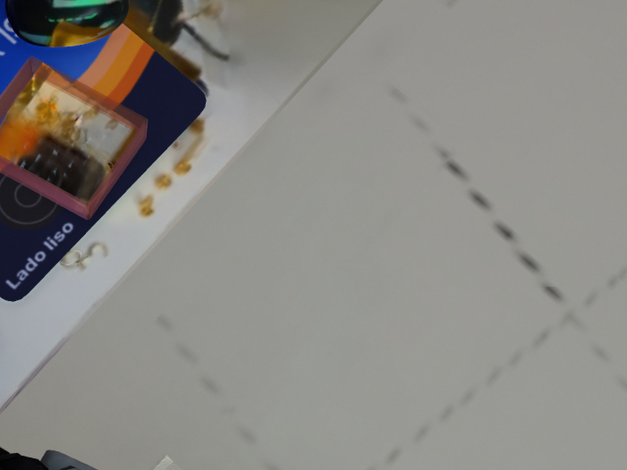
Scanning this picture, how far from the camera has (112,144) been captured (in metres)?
1.036

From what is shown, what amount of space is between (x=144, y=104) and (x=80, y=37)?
7.1 cm

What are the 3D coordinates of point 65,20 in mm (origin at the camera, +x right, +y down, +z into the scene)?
(-188, -163, 1025)

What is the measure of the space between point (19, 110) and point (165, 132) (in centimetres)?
11.3

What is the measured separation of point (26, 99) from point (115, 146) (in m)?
0.077

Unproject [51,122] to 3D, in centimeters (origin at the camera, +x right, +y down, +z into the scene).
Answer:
(-20.0, -8.6, 103.2)

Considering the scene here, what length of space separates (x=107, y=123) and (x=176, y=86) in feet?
0.206

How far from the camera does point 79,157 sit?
103.1cm

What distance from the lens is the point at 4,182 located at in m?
1.022

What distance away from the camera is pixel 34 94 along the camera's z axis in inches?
40.82

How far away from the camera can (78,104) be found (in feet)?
3.412

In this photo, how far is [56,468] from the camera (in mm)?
812

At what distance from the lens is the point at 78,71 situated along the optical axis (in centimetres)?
105.1

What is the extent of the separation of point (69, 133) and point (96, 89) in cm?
4.3

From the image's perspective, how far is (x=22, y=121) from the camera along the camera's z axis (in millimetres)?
1030

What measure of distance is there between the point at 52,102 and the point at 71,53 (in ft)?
0.146

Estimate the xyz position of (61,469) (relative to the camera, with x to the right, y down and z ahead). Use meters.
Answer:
(-0.154, 0.143, 0.833)

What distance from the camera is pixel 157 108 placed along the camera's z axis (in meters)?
1.053
